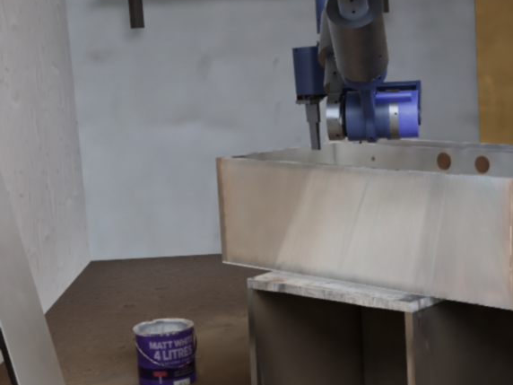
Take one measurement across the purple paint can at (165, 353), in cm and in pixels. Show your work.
Physical span ≈ 17.5 cm
Opposite edges: (136, 354), (195, 353)
Span in the image = √((195 − 136)² + (354 − 353)²) = 59 px
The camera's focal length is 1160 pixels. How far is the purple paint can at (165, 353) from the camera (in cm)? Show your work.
Depth = focal length × physical span / span in the image = 1160 × 17.5 / 59 = 344.1 cm
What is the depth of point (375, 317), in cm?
257.4
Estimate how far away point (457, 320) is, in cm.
218.0
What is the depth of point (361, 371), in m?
2.636
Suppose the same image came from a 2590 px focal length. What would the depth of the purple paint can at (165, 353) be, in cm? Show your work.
Depth = focal length × physical span / span in the image = 2590 × 17.5 / 59 = 768.2 cm
